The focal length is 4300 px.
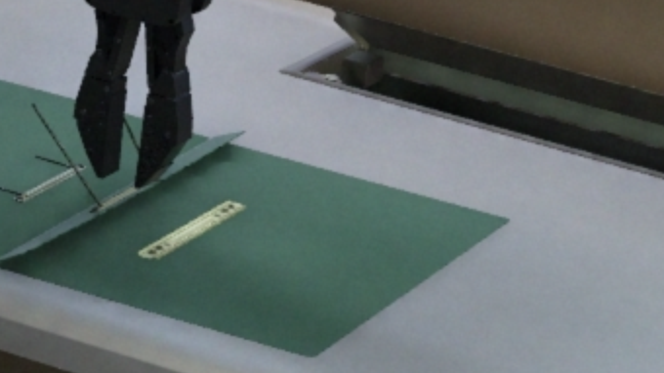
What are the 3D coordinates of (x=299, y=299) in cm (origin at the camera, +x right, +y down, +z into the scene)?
(-2.3, 8.1, 305.7)

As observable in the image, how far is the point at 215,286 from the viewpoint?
3.063m

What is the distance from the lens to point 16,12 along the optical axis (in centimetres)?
359.9

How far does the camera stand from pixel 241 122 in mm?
3405

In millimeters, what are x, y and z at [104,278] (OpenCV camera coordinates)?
(-161, 65, 3052)

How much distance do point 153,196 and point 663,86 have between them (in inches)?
23.03

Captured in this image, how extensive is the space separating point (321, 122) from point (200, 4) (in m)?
0.315

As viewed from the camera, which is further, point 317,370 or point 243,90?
point 243,90

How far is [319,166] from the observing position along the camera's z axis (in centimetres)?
332.8

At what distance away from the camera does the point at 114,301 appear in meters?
3.017

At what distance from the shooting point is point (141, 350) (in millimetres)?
2939

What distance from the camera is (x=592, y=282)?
316.1 centimetres

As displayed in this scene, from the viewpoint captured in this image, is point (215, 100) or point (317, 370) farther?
point (215, 100)

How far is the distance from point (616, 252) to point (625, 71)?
0.438 m

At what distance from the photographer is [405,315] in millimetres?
3056

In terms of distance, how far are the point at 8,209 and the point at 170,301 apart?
0.192 meters
